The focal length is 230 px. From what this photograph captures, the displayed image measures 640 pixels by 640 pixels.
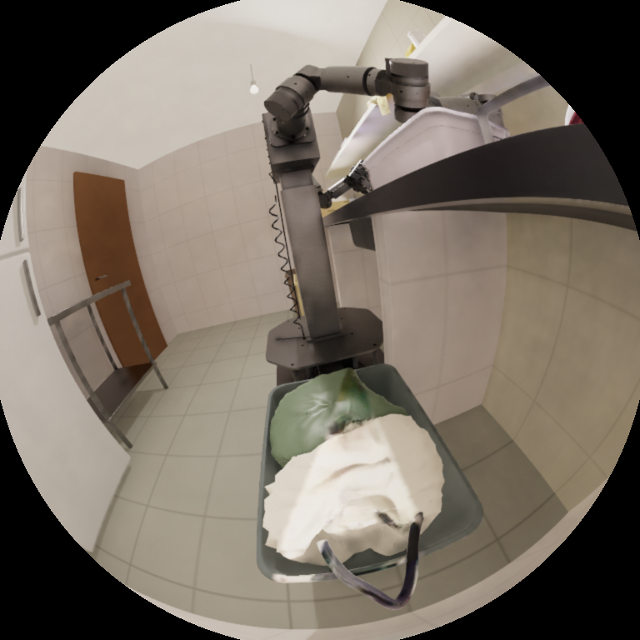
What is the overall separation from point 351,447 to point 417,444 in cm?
11.4

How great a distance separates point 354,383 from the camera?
1.615 ft

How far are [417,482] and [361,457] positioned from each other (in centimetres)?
10.3

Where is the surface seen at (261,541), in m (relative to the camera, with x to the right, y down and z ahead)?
(-0.087, 0.326, 0.213)

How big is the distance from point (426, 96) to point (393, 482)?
67.8cm

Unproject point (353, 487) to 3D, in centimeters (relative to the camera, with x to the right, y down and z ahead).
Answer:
(5.0, 25.0, 27.2)

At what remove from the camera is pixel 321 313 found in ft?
3.120

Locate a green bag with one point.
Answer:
(343, 402)

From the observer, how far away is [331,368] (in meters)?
0.871

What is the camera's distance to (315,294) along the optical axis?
917 mm

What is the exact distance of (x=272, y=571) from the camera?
0.549 feet

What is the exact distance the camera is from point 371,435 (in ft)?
1.171

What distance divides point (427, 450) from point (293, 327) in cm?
93.4

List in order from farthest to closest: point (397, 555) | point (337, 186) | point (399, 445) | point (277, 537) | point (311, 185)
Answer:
point (337, 186) > point (311, 185) > point (397, 555) > point (399, 445) > point (277, 537)

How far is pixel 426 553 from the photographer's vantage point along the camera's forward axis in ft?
0.525

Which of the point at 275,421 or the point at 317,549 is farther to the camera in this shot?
the point at 275,421

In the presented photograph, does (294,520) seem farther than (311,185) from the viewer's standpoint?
No

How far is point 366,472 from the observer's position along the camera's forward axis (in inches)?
11.54
